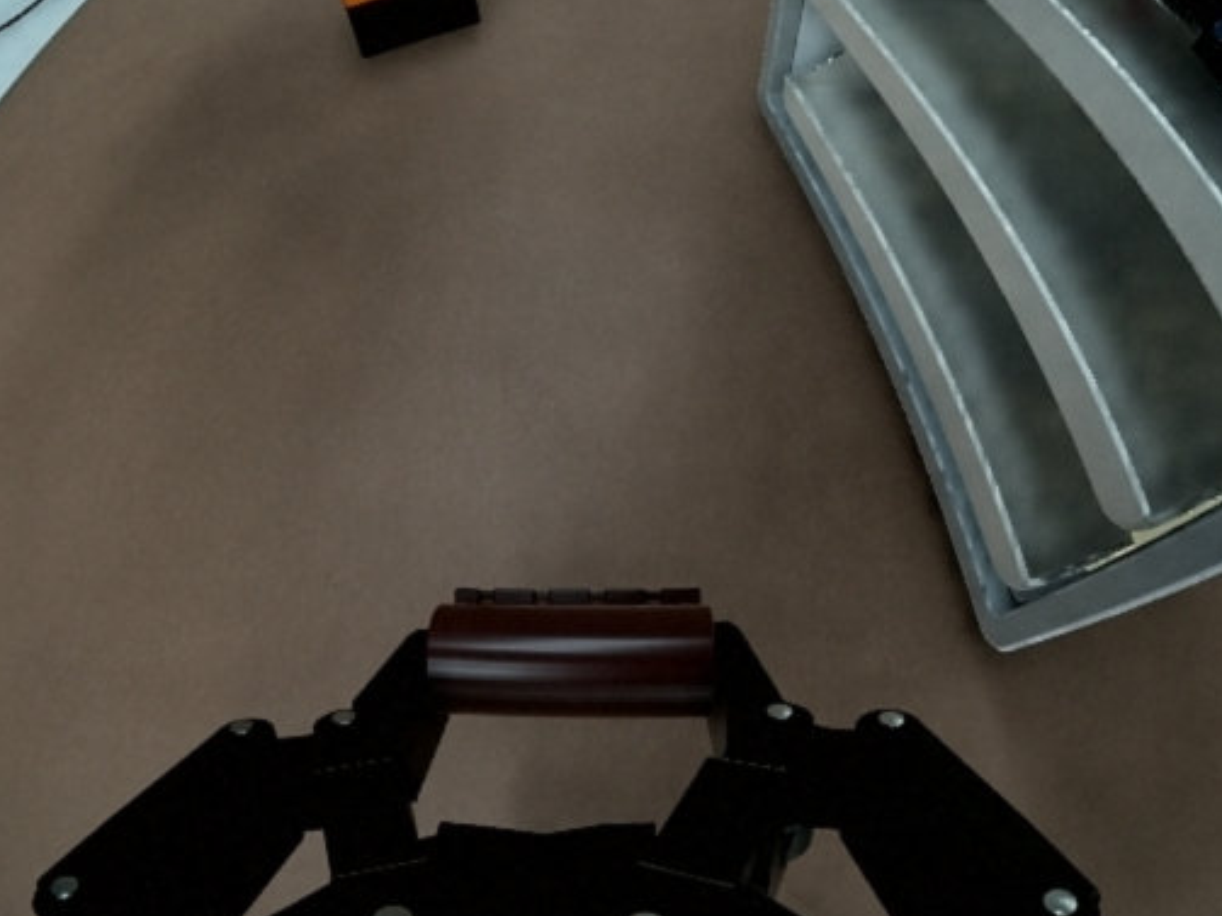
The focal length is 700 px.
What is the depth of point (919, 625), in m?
0.234
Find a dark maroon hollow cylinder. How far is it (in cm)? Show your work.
Position in the image: (477, 642)
Opposite edges: (425, 653), (716, 653)
Size in pixels = 716 − 425 = 291 px
Real size ≈ 6.1 cm
Distance = focal length × real size / size in pixels = 700 × 6.1 / 291 = 14.7 cm
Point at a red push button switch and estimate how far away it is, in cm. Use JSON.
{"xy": [1220, 10], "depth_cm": 11.8}
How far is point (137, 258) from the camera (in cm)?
31.8
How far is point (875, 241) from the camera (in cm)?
25.7
